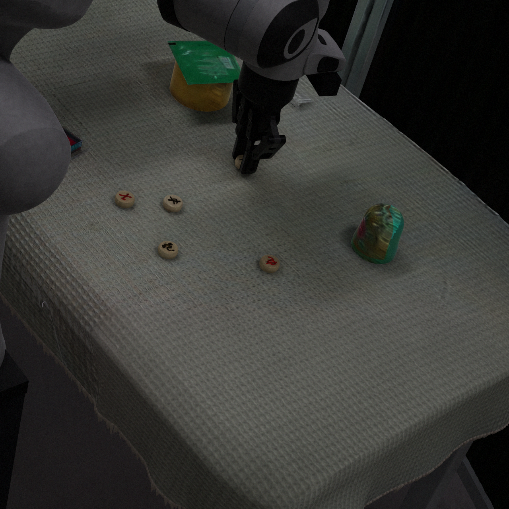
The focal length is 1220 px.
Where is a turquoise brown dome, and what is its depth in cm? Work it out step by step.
Position in the image: (389, 227)
Opposite edges: (367, 261), (390, 204)
Size in pixels = √((390 − 367)² + (261 − 204)²) = 61 px
Real size ≈ 7.9 cm
Distance from the camera = focal length × real size ÷ size in pixels = 1220 × 7.9 ÷ 61 = 158.0 cm
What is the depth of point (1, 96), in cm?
100.8
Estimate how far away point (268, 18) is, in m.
1.371
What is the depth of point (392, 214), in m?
1.560
